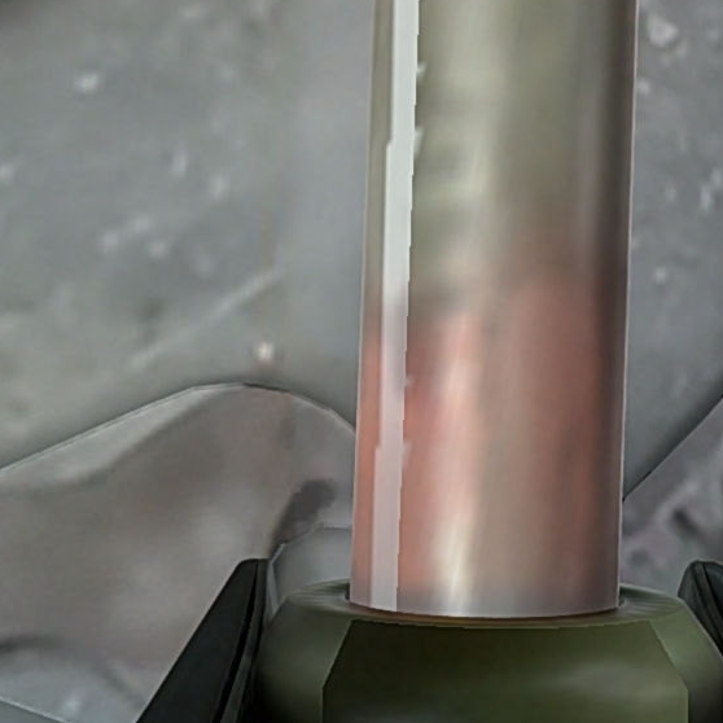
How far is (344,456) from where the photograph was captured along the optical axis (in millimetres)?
178

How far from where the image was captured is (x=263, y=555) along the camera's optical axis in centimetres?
17.2

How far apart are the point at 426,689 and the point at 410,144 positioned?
0.046 meters

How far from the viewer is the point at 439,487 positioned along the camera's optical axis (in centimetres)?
8.1

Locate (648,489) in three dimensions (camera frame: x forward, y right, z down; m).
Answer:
(0.191, 0.059, 0.026)

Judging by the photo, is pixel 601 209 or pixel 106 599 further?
pixel 106 599

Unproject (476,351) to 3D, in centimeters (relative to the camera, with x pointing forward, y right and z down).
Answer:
(8.1, 1.0, -0.1)

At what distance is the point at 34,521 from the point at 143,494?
0.060 feet

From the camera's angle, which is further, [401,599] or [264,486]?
[264,486]

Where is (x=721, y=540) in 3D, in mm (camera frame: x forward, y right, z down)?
(184, 71, 36)

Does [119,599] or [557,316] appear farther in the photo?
[119,599]

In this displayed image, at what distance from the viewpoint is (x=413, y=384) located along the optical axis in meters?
0.083

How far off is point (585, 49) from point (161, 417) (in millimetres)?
108

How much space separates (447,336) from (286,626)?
1.15 inches

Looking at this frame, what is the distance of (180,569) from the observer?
0.167 meters

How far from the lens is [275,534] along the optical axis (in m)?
0.173

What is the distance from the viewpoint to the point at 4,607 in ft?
0.519

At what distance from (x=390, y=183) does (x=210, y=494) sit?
9.7 cm

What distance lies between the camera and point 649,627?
0.076 meters

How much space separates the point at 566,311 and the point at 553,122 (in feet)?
0.054

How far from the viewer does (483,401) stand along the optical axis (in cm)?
8.0
